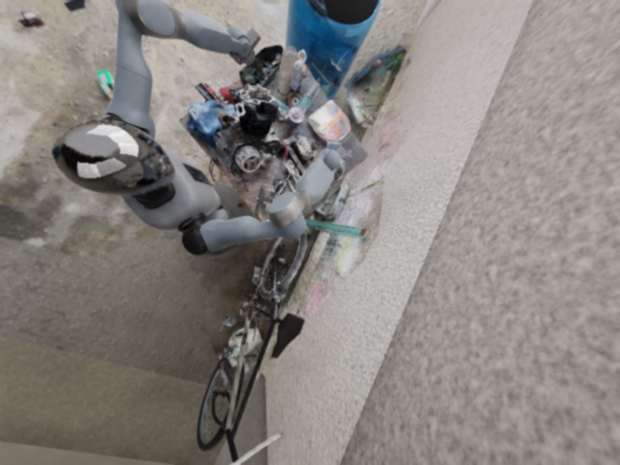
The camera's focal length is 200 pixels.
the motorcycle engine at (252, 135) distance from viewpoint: 94.6 centimetres
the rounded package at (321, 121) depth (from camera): 121.7 centimetres
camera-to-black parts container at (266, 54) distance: 112.3 centimetres
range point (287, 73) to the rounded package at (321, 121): 35.1 centimetres
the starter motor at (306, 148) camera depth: 117.3 centimetres
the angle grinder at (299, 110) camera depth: 113.5 centimetres
